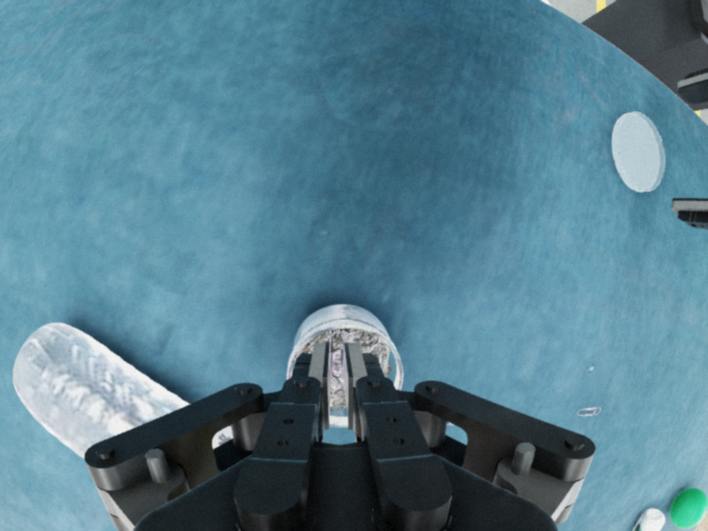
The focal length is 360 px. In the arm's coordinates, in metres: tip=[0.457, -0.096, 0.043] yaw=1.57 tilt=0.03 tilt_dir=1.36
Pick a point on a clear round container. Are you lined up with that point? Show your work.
Clear round container: at (330, 319)
Spot straight below the gripper: (335, 346)
Gap right in the picture ≈ -0.002 m
Gap up in the picture ≈ 0.014 m
Picture right, in the arm's axes = (cos(yaw), sin(yaw)) = (cos(1.57), sin(1.57)) = (0.001, 1.000)
Picture up, in the arm's axes = (-sin(yaw), cos(yaw)) = (-1.000, 0.001)
Move = gap right * picture right + gap up * picture up = -0.002 * (0.001, 1.000) + 0.014 * (-1.000, 0.001) = (-0.014, -0.002) m
Target = tip + move = (0.457, -0.096) + (-0.014, -0.002) = (0.443, -0.098) m
Length of the move = sqrt((-0.014)^2 + (-0.002)^2) = 0.014 m
Lined up (within 0.02 m)? 0.014 < 0.02, so yes
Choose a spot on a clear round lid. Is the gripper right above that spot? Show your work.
Clear round lid: at (637, 155)
Spot straight below the gripper: (335, 346)
Gap right in the picture ≈ 0.228 m
Gap up in the picture ≈ 0.119 m
Picture right, in the arm's axes = (cos(yaw), sin(yaw)) = (cos(1.57), sin(1.57)) = (0.001, 1.000)
Picture up, in the arm's axes = (-sin(yaw), cos(yaw)) = (-1.000, 0.001)
Move = gap right * picture right + gap up * picture up = 0.228 * (0.001, 1.000) + 0.119 * (-1.000, 0.001) = (-0.119, 0.228) m
Target = tip + move = (0.457, -0.096) + (-0.119, 0.228) = (0.338, 0.132) m
Length of the move = sqrt((-0.119)^2 + 0.228^2) = 0.257 m
Lined up (within 0.02 m)? 0.257 >= 0.02, so no
